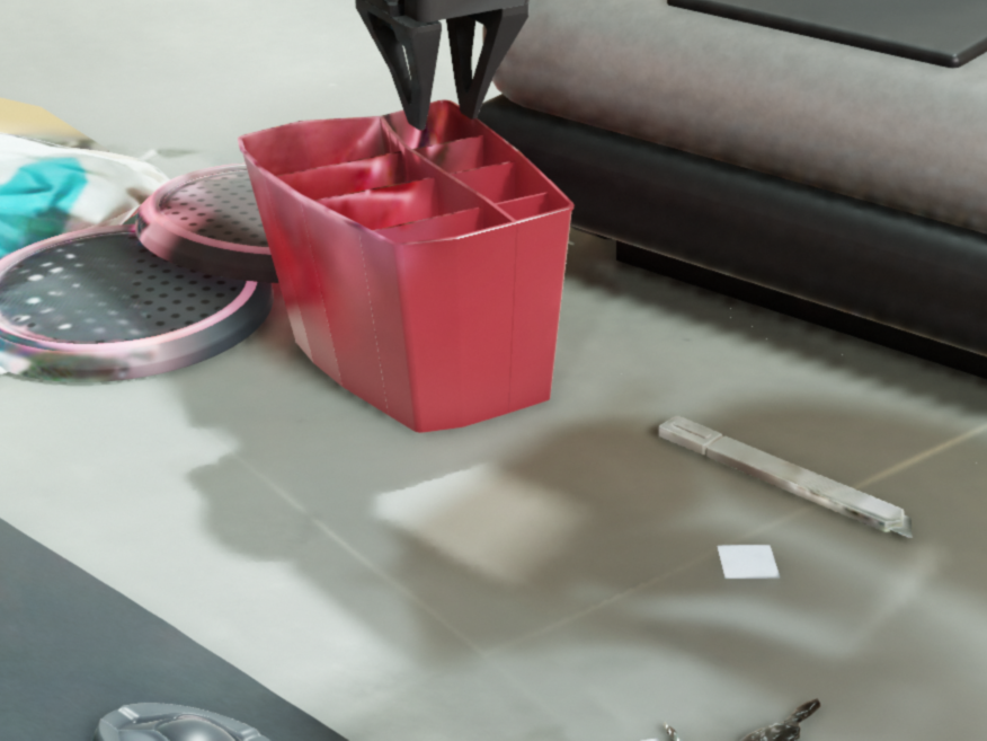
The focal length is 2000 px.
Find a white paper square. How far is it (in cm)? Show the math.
Pixel: (732, 564)
Edge pixels: (721, 561), (775, 561)
Apparent size = 775 - 721 = 54 px
Physical size ≈ 2.8 cm
Distance = focal length · physical size / apparent size = 2000 · 2.8 / 54 = 103.7 cm
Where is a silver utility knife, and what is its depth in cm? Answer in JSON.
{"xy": [684, 435], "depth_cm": 114.9}
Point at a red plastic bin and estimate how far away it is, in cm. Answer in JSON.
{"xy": [397, 257], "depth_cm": 110.9}
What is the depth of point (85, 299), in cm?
130.6
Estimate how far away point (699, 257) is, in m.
1.233
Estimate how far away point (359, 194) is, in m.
1.184
